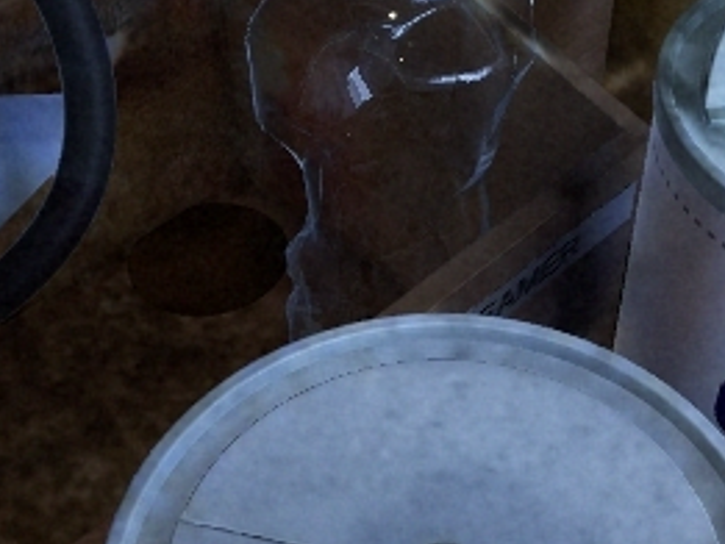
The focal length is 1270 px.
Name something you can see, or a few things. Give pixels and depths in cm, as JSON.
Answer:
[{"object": "bottle", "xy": [409, 120], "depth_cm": 26.3}]

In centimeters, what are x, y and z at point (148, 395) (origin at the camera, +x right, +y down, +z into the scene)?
(-6.5, 3.8, 39.0)

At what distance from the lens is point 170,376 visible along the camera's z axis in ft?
1.30

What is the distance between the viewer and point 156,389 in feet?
1.28

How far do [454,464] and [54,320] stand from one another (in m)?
0.28

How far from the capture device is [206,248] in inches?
17.10

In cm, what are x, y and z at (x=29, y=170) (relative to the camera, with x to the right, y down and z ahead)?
(-5.9, -1.8, 23.1)

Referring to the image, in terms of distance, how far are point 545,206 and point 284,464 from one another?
148mm

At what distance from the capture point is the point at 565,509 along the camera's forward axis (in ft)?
0.48

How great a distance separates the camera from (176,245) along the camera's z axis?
0.44 m

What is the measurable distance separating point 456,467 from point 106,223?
292 mm

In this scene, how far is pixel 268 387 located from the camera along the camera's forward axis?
162 mm

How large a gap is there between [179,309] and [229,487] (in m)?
0.27

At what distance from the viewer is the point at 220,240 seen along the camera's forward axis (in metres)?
0.44

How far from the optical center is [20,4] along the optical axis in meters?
0.36

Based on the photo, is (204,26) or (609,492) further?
(204,26)
